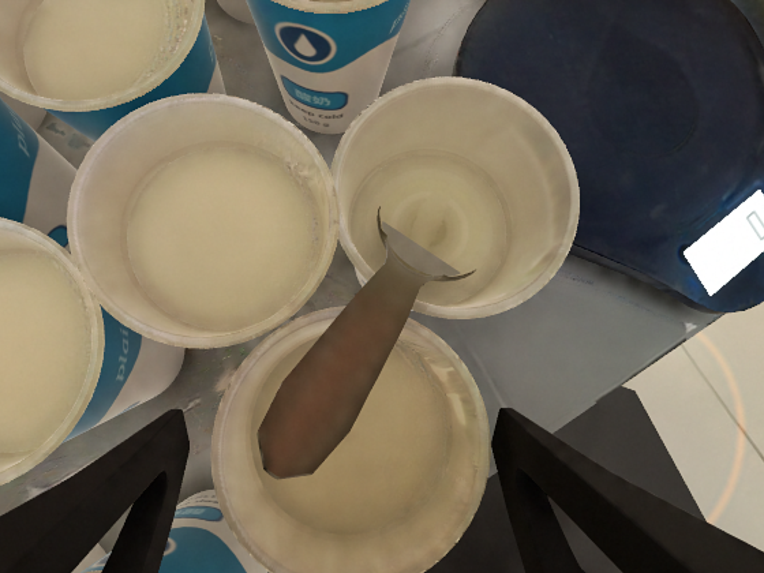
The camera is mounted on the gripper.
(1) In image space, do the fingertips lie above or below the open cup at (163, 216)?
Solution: below
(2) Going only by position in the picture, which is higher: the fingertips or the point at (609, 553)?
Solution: the fingertips
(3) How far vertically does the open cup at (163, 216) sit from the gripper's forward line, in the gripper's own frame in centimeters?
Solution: up by 4.3
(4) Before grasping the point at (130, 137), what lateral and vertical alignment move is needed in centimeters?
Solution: left by 5.9 / up by 6.7
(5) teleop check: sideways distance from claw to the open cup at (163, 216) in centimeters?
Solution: left by 5.6
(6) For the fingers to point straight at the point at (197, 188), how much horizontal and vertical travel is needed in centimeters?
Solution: left by 4.6 / up by 5.0
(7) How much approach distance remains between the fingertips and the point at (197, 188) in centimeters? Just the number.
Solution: 5.4
